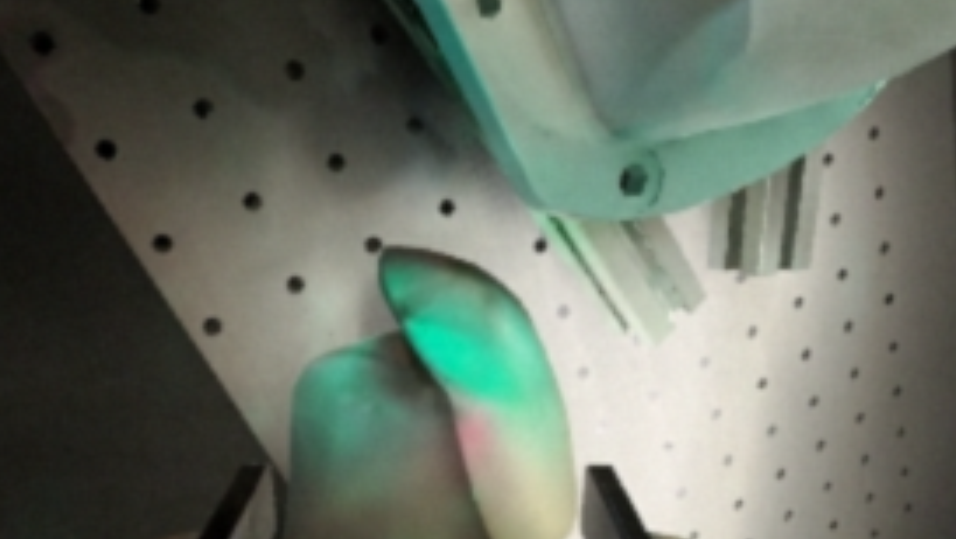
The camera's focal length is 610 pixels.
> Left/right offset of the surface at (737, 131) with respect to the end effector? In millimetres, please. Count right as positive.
82
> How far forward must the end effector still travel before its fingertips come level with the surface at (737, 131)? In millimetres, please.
16
